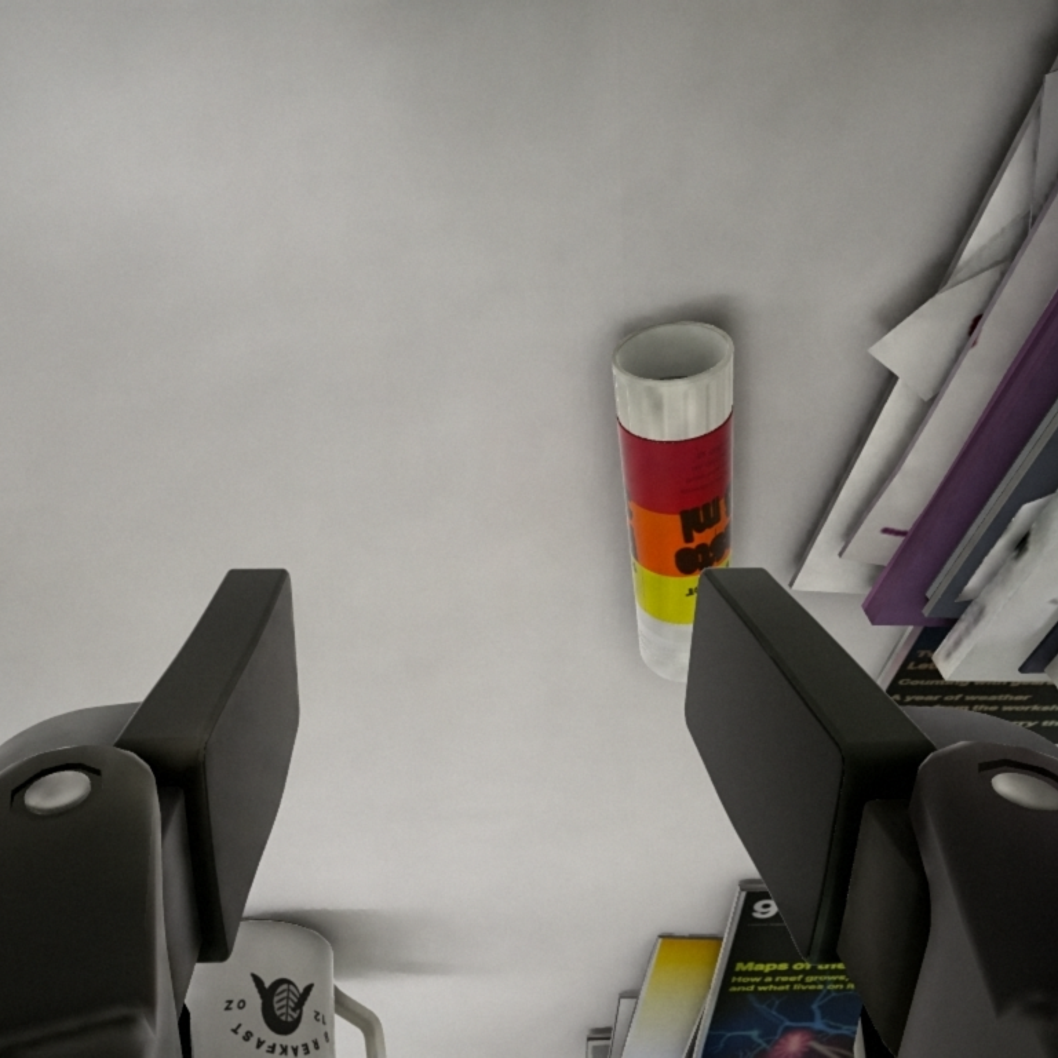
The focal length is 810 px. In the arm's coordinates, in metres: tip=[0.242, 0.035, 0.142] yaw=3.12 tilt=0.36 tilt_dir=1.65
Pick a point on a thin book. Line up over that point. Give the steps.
Thin book: at (1054, 558)
Going straight down, the gripper lands at: (452, 249)
Error right in the image ~ 0.156 m
Error up in the image ~ -0.067 m
Image right, in the arm's axes = (cos(yaw), sin(yaw)) = (cos(3.12), sin(3.12)) = (-1.000, 0.022)
Image up, in the arm's axes = (-sin(yaw), cos(yaw)) = (-0.022, -1.000)
Move = error right * image right + error up * image up = 0.156 * (-1.000, 0.022) + (-0.067) * (-0.022, -1.000) = (-0.155, 0.070) m
New position = tip + move = (0.242, 0.035) + (-0.155, 0.070) = (0.087, 0.105) m
Distance to move = sqrt((-0.155)**2 + 0.070**2) = 0.170 m
Lined up to begin with (within 0.02 m)? 0.170 >= 0.02, so no
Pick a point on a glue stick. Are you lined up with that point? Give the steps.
Glue stick: at (663, 507)
Going straight down, the gripper lands at: (452, 249)
Error right in the image ~ 0.055 m
Error up in the image ~ -0.059 m
Image right, in the arm's axes = (cos(yaw), sin(yaw)) = (cos(3.12), sin(3.12)) = (-1.000, 0.022)
Image up, in the arm's axes = (-sin(yaw), cos(yaw)) = (-0.022, -1.000)
Move = error right * image right + error up * image up = 0.055 * (-1.000, 0.022) + (-0.059) * (-0.022, -1.000) = (-0.054, 0.060) m
New position = tip + move = (0.242, 0.035) + (-0.054, 0.060) = (0.188, 0.095) m
Distance to move = sqrt((-0.054)**2 + 0.060**2) = 0.081 m
Lined up (within 0.02 m)? 0.081 >= 0.02, so no
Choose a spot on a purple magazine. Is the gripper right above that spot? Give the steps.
Purple magazine: at (985, 467)
Going straight down, the gripper lands at: (452, 249)
Error right in the image ~ 0.137 m
Error up in the image ~ -0.047 m
Image right, in the arm's axes = (cos(yaw), sin(yaw)) = (cos(3.12), sin(3.12)) = (-1.000, 0.022)
Image up, in the arm's axes = (-sin(yaw), cos(yaw)) = (-0.022, -1.000)
Move = error right * image right + error up * image up = 0.137 * (-1.000, 0.022) + (-0.047) * (-0.022, -1.000) = (-0.136, 0.050) m
New position = tip + move = (0.242, 0.035) + (-0.136, 0.050) = (0.106, 0.085) m
Distance to move = sqrt((-0.136)**2 + 0.050**2) = 0.145 m
Lined up (within 0.02 m)? 0.145 >= 0.02, so no
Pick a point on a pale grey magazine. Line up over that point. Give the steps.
Pale grey magazine: at (929, 453)
Going straight down, the gripper lands at: (452, 249)
Error right in the image ~ 0.126 m
Error up in the image ~ -0.048 m
Image right, in the arm's axes = (cos(yaw), sin(yaw)) = (cos(3.12), sin(3.12)) = (-1.000, 0.022)
Image up, in the arm's axes = (-sin(yaw), cos(yaw)) = (-0.022, -1.000)
Move = error right * image right + error up * image up = 0.126 * (-1.000, 0.022) + (-0.048) * (-0.022, -1.000) = (-0.125, 0.051) m
New position = tip + move = (0.242, 0.035) + (-0.125, 0.051) = (0.117, 0.086) m
Distance to move = sqrt((-0.125)**2 + 0.051**2) = 0.135 m
Lined up to begin with (within 0.02 m)? 0.135 >= 0.02, so no
